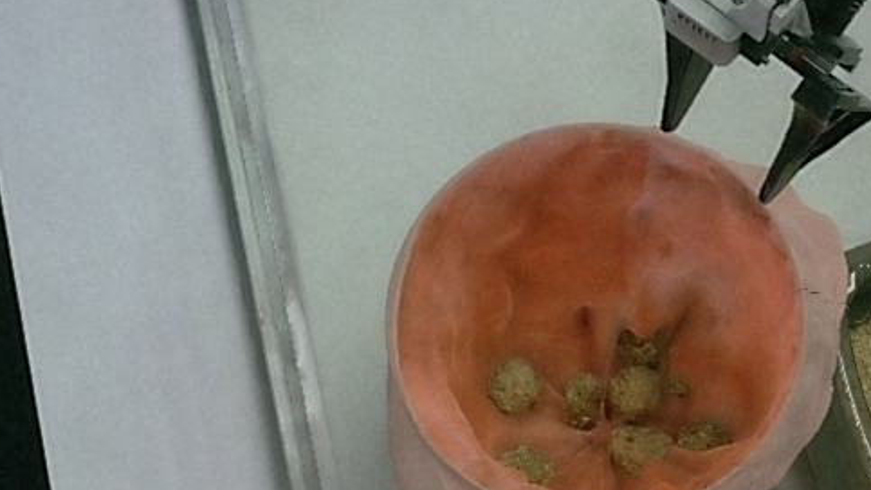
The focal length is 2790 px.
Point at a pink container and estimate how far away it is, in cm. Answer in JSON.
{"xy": [779, 251], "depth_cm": 158.5}
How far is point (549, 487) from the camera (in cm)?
177.9
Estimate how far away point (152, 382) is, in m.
1.19
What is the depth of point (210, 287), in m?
1.62
